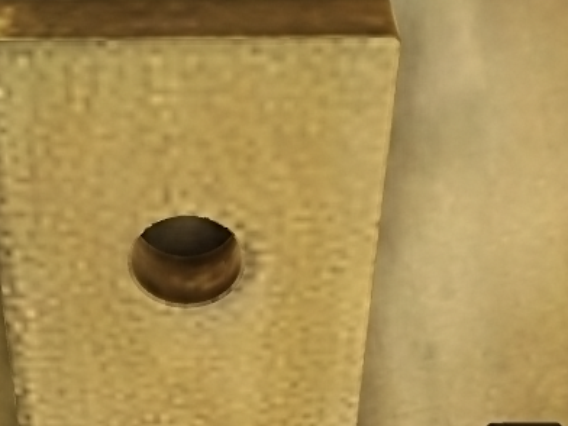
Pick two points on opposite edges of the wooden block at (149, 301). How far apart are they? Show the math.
True size ≈ 4.1 cm
Endpoints: (2, 303), (370, 300)
Apparent size = sqrt((370 - 2)^2 + (303 - 300)^2) = 368 px
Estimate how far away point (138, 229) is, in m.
0.14
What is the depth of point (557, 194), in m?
0.15
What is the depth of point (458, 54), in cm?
13.4
